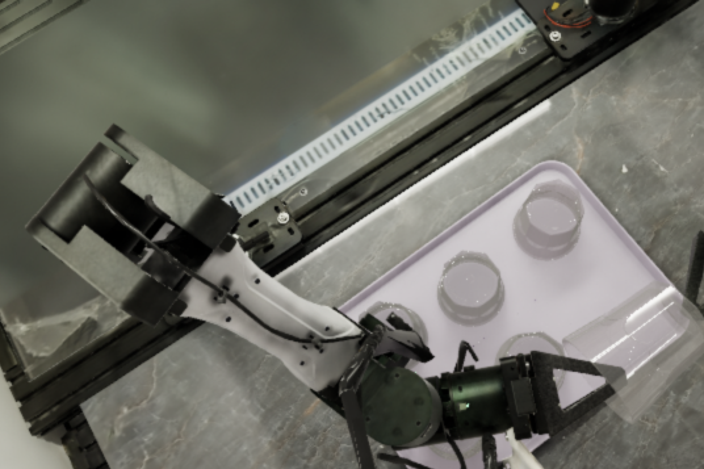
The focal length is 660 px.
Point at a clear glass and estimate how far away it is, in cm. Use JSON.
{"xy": [646, 326], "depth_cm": 50.1}
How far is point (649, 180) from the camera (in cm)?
83.5
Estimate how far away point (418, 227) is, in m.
0.845
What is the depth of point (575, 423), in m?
0.766
